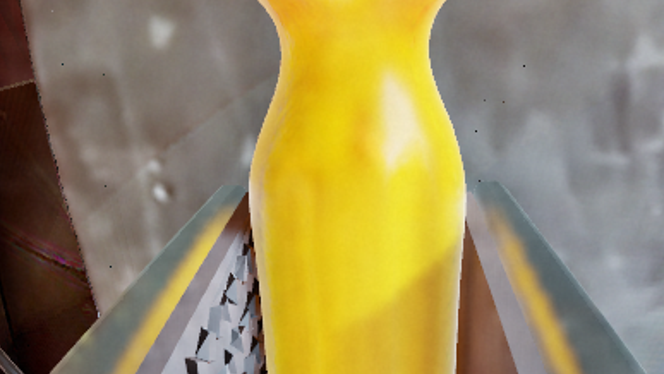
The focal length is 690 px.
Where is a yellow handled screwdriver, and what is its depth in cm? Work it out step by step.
Location: (364, 57)
Edges: (259, 138), (456, 138)
Apparent span = 456 − 259 = 197 px
Actual span ≈ 2.1 cm
Distance from the camera = focal length × actual span ÷ apparent span = 690 × 2.1 ÷ 197 = 7.4 cm
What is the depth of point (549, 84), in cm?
11.4
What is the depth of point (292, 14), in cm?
6.7
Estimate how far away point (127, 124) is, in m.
0.12
